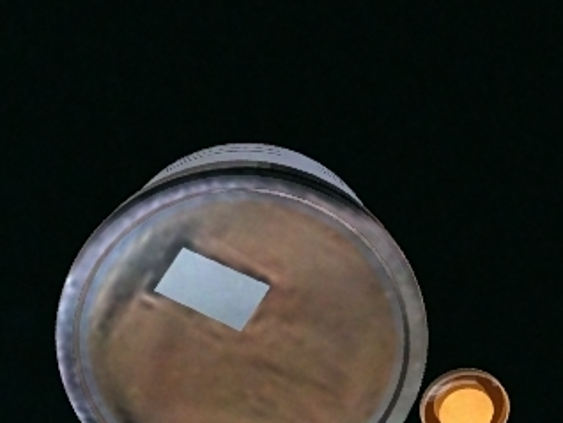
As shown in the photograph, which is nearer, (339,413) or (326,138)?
(339,413)

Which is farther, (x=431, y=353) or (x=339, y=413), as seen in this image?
(x=431, y=353)

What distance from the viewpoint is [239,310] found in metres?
0.130

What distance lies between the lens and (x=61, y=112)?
175 mm

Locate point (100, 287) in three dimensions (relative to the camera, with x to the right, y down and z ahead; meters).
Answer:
(-0.041, 0.017, 0.128)

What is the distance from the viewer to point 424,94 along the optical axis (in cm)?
17.7

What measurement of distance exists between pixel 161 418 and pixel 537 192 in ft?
0.431

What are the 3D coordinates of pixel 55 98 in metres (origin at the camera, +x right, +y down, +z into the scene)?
(-0.068, -0.034, 0.174)

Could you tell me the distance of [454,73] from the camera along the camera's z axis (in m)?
0.176

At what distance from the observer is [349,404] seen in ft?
0.448

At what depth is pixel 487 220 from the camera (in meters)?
0.187

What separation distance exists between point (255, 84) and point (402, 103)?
0.044 m

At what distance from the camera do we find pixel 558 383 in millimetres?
200

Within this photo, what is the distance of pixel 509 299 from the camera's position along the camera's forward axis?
0.633 feet

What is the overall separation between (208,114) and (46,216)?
0.200 feet

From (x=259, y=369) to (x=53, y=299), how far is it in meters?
0.089
